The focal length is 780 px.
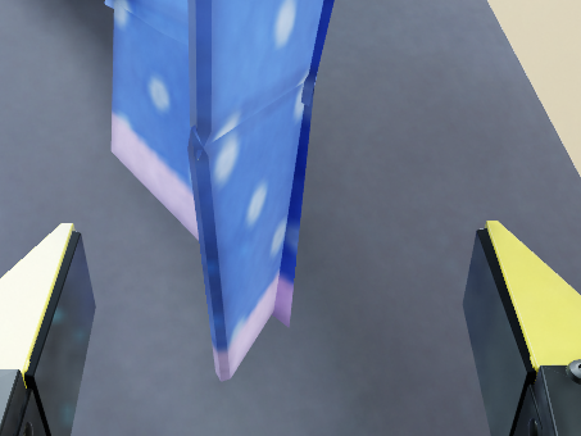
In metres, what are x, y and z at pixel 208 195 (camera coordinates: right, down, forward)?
(-0.015, -0.004, 0.139)

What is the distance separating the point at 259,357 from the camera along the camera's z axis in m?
0.30

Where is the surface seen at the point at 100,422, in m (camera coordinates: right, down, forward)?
(-0.067, 0.072, 0.274)

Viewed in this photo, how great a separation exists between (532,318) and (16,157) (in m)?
0.25

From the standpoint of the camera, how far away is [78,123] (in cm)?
33.0

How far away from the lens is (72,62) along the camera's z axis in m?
0.34

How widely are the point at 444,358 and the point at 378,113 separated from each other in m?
0.12

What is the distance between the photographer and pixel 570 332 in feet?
0.37

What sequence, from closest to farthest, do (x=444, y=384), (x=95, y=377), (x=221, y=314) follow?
(x=221, y=314) → (x=95, y=377) → (x=444, y=384)

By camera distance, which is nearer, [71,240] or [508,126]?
[71,240]

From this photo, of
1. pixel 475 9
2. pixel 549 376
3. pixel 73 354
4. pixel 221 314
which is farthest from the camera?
pixel 475 9

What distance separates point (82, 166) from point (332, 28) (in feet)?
0.47

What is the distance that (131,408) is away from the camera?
0.28 meters

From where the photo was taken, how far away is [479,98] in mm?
381

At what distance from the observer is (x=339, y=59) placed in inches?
14.79

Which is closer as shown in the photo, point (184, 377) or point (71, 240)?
point (71, 240)

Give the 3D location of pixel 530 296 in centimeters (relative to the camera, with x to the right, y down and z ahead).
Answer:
(3.6, 1.2, 11.9)

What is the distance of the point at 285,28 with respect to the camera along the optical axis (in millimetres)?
145

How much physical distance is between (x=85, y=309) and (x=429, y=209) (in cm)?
22.9

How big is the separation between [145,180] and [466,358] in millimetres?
155

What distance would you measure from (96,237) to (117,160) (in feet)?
0.12

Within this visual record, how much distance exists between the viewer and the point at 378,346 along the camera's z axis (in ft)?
1.01

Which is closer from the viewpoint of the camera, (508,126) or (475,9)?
(508,126)
